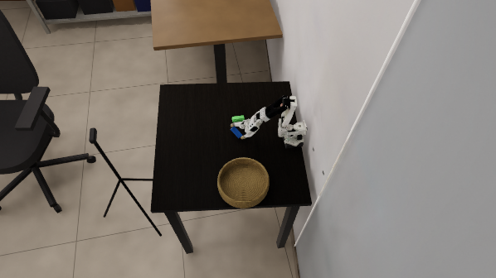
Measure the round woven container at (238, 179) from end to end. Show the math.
Actual span ≈ 20.5 cm
Endpoints: (217, 182), (269, 182)
Span in the image = 269 - 217 = 52 px
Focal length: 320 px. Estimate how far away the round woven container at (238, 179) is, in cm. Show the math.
Distance from the camera = focal length × actual span / span in the image = 320 × 20.5 / 52 = 126.2 cm
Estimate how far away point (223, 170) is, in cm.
133.0
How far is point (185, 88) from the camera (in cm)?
160.6
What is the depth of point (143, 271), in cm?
182.3
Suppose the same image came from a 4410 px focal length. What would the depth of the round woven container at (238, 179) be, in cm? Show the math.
Distance from the camera = focal length × actual span / span in the image = 4410 × 20.5 / 52 = 1738.6 cm
